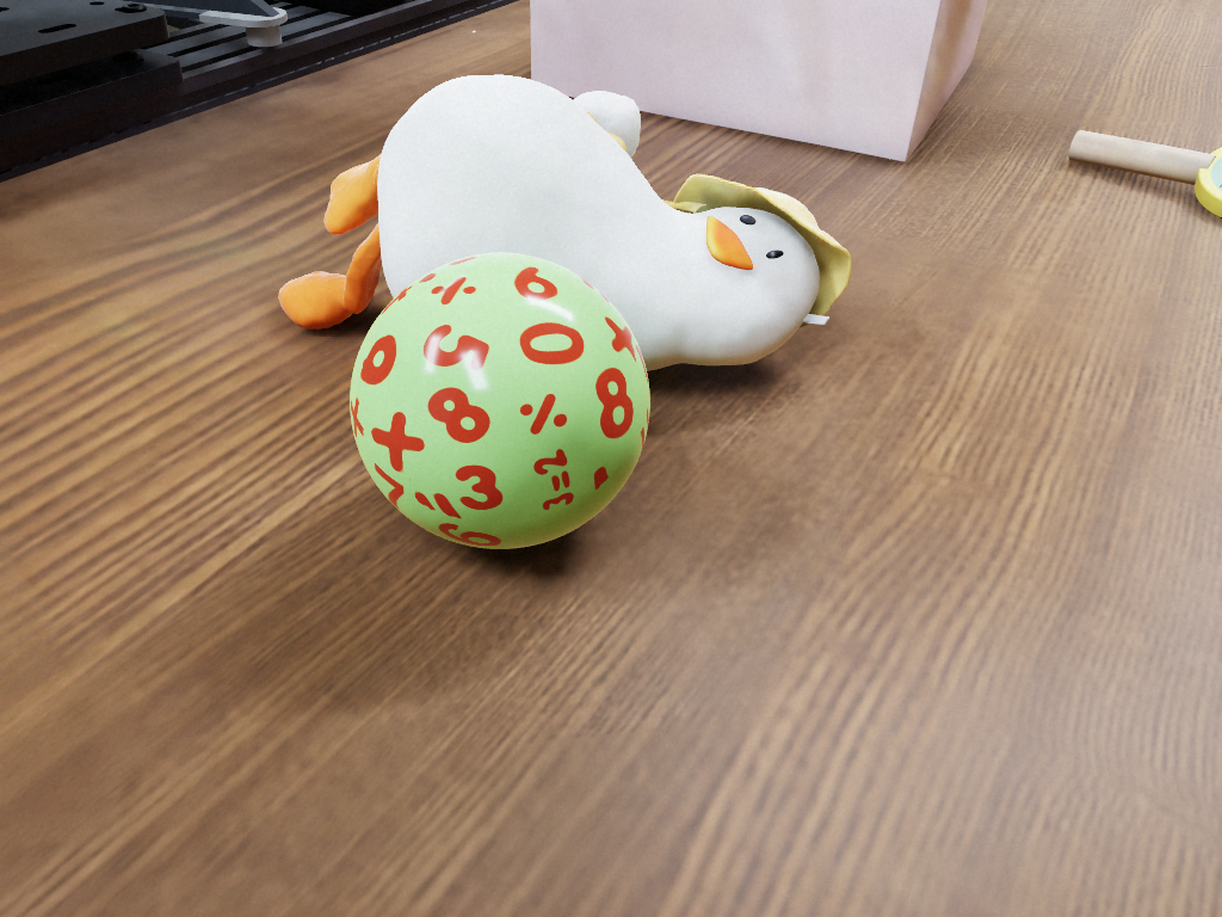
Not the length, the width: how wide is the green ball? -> 6.2 cm.
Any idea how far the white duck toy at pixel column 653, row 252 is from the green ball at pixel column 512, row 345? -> 8.6 cm.
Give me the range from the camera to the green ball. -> 19.9 cm.
